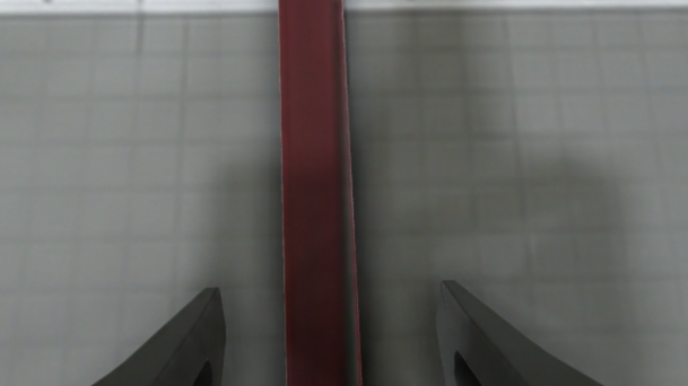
forward gap from the jaw tips along the tool axis to the spot at pixel (371, 134) - 4.0 centimeters.
the spot at pixel (611, 67) vs the spot at pixel (244, 235) gripper proximity - The spot at pixel (244, 235).
jaw alignment to the spot at pixel (371, 134) - Right: 1.2 centimeters; up: 2.3 centimeters.
